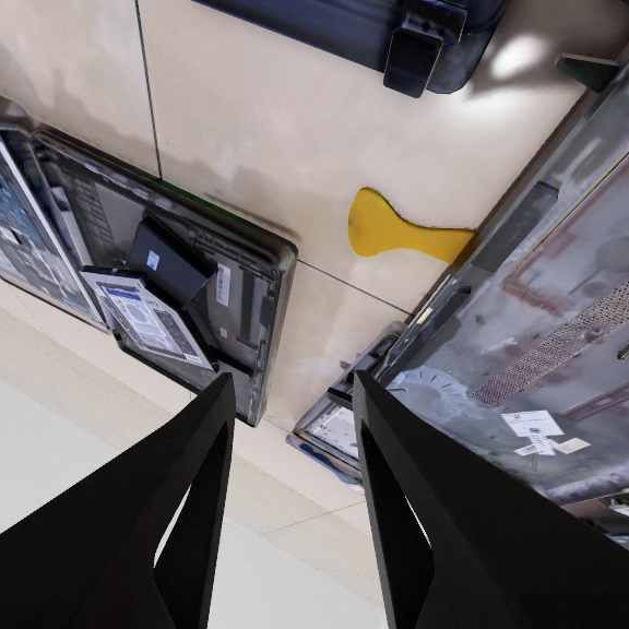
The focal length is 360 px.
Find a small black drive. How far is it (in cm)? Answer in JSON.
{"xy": [150, 248], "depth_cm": 30.5}
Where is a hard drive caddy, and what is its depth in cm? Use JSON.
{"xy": [144, 310], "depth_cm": 37.4}
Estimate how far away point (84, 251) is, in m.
0.401
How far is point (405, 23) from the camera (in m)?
0.144
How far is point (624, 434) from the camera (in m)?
0.259
